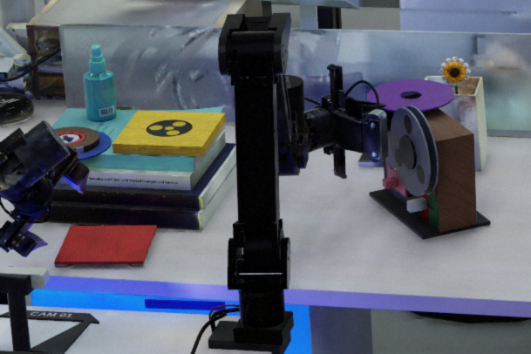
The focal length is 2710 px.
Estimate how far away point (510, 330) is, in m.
5.37
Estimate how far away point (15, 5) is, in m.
4.62
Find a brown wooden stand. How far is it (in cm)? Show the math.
Location: (423, 169)
Edges: (410, 106), (435, 237)
Apparent size = √((435 − 410)² + (237 − 106)²) = 133 px
Actual size ≈ 19.7 cm
Distance = focal length × actual size ÷ apparent size = 2710 × 19.7 ÷ 133 = 401.4 cm
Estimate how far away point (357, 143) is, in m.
3.88
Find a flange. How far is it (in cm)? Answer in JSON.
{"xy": [430, 89], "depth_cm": 404.1}
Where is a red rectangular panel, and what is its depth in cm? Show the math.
Location: (88, 239)
Edges: (61, 246), (149, 245)
Apparent size = √((149 − 61)² + (246 − 245)²) = 88 px
Actual size ≈ 13.0 cm
Distance = focal length × actual size ÷ apparent size = 2710 × 13.0 ÷ 88 = 400.3 cm
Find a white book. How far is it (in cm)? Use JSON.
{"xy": [112, 176], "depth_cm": 405.0}
